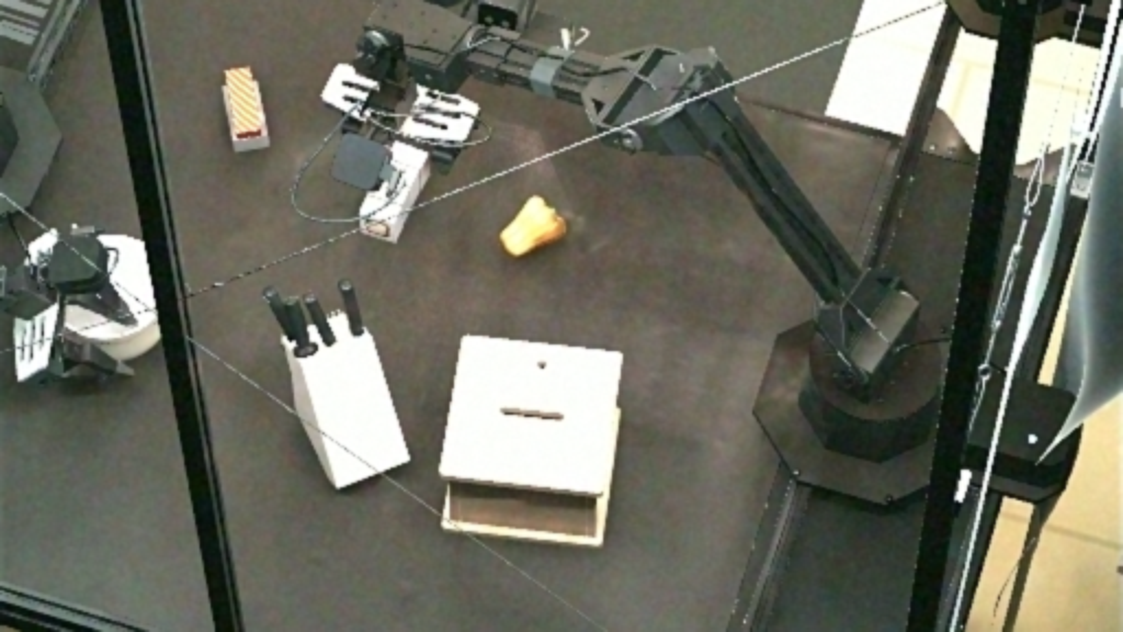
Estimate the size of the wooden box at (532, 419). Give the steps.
Real size ≈ 18.2 cm
Edge pixels: (518, 539), (541, 344)
Size in pixels = √((541 - 518)² + (539 - 344)²) = 196 px
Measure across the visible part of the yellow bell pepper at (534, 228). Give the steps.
Real size ≈ 6.2 cm
Edge pixels: (509, 254), (554, 208)
Size in pixels = √((554 - 509)² + (254 - 208)²) = 64 px
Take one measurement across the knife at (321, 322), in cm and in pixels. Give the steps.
Real size ≈ 5.8 cm
Edge pixels: (306, 291), (332, 346)
Size in pixels = √((332 - 306)² + (346 - 291)²) = 61 px
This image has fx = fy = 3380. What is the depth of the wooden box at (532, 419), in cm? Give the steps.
Depth = focal length × real size / size in pixels = 3380 × 18.2 / 196 = 313.9 cm
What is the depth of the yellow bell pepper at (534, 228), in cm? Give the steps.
Depth = focal length × real size / size in pixels = 3380 × 6.2 / 64 = 327.4 cm
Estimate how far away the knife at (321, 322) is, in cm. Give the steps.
Depth = focal length × real size / size in pixels = 3380 × 5.8 / 61 = 321.4 cm
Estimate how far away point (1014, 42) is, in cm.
195.7
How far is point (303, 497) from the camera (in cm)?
315.5
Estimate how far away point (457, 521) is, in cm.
312.9
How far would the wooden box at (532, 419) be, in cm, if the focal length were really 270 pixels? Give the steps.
Depth = focal length × real size / size in pixels = 270 × 18.2 / 196 = 25.1 cm
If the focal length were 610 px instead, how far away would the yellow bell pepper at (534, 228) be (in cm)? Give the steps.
Depth = focal length × real size / size in pixels = 610 × 6.2 / 64 = 59.1 cm
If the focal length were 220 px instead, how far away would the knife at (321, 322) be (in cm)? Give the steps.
Depth = focal length × real size / size in pixels = 220 × 5.8 / 61 = 20.9 cm
